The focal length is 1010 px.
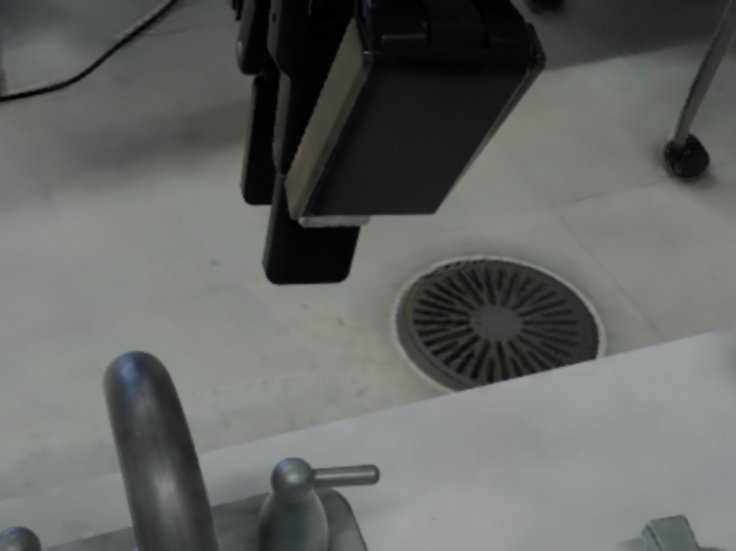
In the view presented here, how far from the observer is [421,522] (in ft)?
1.43

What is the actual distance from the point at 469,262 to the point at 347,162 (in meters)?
1.06

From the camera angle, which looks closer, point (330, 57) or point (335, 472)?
point (330, 57)

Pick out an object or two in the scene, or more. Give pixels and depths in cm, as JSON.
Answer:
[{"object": "gray faucet spout", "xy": [166, 479], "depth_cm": 25.2}, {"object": "faucet handle", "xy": [300, 529], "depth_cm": 38.1}]

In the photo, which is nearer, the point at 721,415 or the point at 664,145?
the point at 721,415

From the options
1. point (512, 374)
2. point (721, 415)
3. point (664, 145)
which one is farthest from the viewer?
point (664, 145)

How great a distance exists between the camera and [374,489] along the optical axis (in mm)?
448

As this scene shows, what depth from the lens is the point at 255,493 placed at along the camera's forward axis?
1.455 feet

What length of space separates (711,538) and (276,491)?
19.5 cm

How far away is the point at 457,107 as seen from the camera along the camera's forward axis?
17.7 cm

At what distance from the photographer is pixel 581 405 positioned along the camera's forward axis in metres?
0.49

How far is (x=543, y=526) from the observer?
1.436 feet

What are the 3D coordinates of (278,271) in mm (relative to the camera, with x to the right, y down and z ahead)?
(-23, -1, 254)

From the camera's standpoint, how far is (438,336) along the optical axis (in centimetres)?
114.5

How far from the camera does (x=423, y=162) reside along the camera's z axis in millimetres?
193

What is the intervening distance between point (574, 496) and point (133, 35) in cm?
135.0

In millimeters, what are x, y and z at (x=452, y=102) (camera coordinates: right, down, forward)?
(15, -30, 175)

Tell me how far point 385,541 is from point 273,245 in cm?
21.8
